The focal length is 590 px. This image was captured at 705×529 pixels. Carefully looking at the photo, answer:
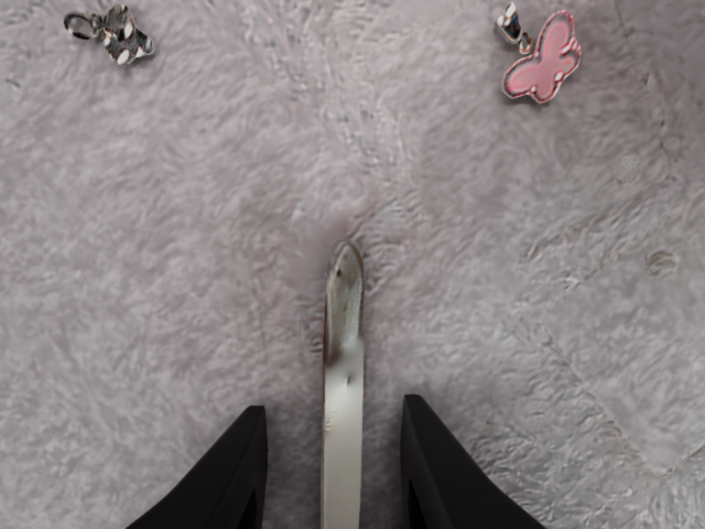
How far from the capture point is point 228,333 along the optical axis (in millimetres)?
110

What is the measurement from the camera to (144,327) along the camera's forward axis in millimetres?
110

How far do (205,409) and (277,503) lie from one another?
0.077 ft

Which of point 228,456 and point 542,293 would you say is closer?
point 228,456

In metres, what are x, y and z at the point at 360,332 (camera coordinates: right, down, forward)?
(0.002, 0.012, 0.107)

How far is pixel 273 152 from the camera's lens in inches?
4.13

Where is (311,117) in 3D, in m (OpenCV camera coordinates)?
(-0.007, -0.026, 0.104)

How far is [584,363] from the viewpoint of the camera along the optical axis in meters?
0.11

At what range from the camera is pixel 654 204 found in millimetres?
107

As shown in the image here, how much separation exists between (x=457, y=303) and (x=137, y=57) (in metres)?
0.07

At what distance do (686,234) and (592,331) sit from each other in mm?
24

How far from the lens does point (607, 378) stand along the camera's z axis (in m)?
0.11

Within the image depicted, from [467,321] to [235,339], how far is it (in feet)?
0.14

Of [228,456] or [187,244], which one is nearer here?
[228,456]

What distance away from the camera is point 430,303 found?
0.11 m

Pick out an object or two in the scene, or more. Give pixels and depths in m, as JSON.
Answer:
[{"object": "silver tweezers", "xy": [339, 450], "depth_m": 0.109}, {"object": "pink butterfly pendant", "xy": [535, 69], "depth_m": 0.100}, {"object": "silver pendant", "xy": [115, 30], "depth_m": 0.098}]

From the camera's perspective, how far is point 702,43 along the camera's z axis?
10.2 centimetres
